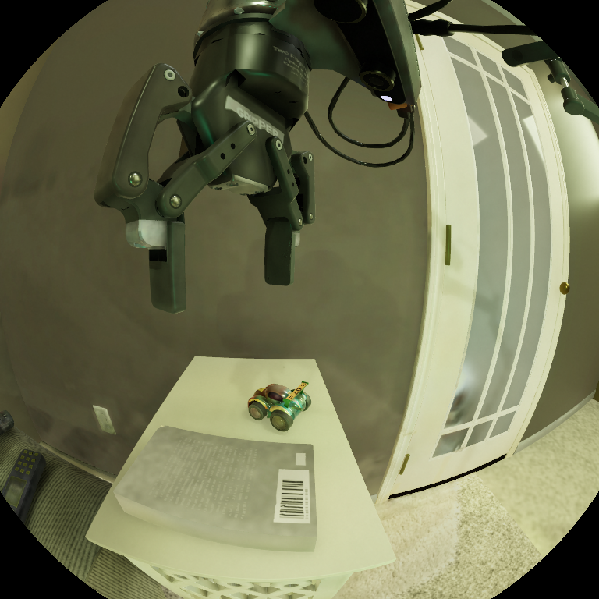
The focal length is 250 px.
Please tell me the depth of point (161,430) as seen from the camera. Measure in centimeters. 21.0 centimeters
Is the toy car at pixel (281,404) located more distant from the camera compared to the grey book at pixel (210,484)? Yes
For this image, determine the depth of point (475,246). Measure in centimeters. 57.3 centimeters
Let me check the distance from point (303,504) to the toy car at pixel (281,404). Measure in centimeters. 14.8 centimeters
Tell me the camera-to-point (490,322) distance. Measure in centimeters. 62.8 centimeters
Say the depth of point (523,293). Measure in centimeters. 62.3 centimeters
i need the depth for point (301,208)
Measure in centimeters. 18.8 centimeters
